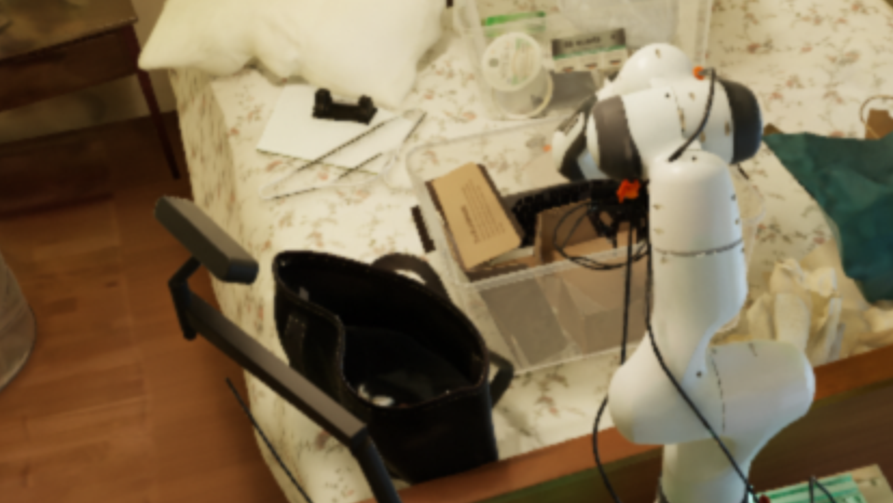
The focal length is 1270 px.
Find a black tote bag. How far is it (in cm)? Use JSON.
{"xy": [395, 357], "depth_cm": 195.0}
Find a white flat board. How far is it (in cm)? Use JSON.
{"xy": [285, 134], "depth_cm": 266.8}
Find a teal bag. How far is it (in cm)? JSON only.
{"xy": [861, 184], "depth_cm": 213.9}
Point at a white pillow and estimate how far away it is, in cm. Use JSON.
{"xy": [363, 7], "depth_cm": 271.8}
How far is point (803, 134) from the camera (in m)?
2.235
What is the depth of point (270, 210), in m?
2.508
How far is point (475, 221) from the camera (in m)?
2.097
